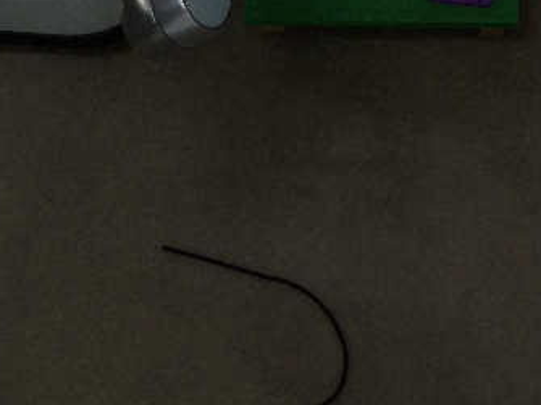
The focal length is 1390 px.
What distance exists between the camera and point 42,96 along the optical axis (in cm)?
238.5

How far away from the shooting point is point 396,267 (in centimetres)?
223.2

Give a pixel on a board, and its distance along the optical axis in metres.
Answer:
(309, 10), 2.291 metres

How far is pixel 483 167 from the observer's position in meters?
2.271

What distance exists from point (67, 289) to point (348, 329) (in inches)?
17.89

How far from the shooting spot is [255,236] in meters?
2.270

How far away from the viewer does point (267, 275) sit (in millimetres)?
2241

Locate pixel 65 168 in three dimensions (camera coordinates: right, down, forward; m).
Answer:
(-0.336, -0.057, 2.338)

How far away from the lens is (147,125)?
2349mm

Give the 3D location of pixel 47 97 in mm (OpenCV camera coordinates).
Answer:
(-374, -178, 2383)

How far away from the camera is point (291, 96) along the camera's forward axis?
2.343 metres

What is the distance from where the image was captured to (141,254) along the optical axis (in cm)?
227.8
